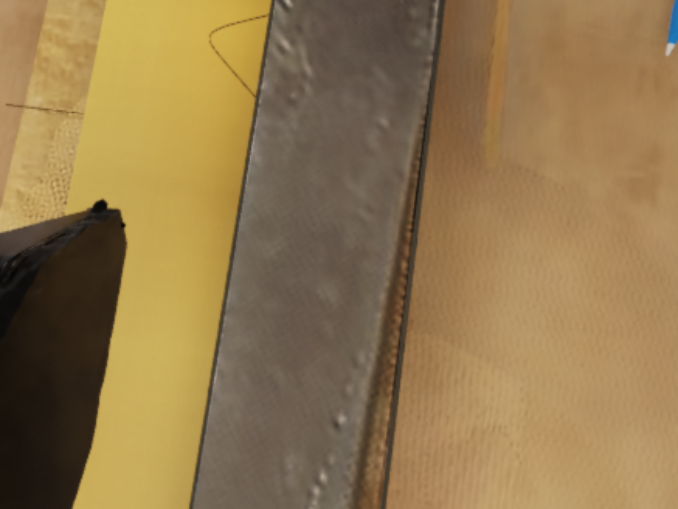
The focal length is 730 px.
- From where this photo was taken, how far away is the surface at column 281, row 332? (Unit: centimetres) Format: JSON
- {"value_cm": 14.6}
- If I'm looking through this camera, how far away is the surface at column 343, row 86? (Unit: centimetres) Format: JSON
- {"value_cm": 14.9}
- Find the distance between the surface at column 129, row 90 and the camera. (Unit: centimetres) Format: JSON
- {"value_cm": 16.4}
- distance the surface at column 281, row 332 and the surface at column 365, row 387
(Unit: centimetres) Format: JSON
- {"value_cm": 1.9}
- Depth estimate for the surface at column 185, row 320, please. (Unit: centimetres) Format: JSON
- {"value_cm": 16.1}
- What distance is the surface at column 227, row 146 from the camera at? (Unit: centimetres) Format: JSON
- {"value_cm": 16.4}
- What's the distance between the surface at column 129, row 90 and the surface at column 185, row 320? (Unit: centimetres) Format: JSON
- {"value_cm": 5.4}
- The surface at column 365, row 387 is how far from the camera? (Unit: centimetres) Format: JSON
- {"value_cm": 14.4}
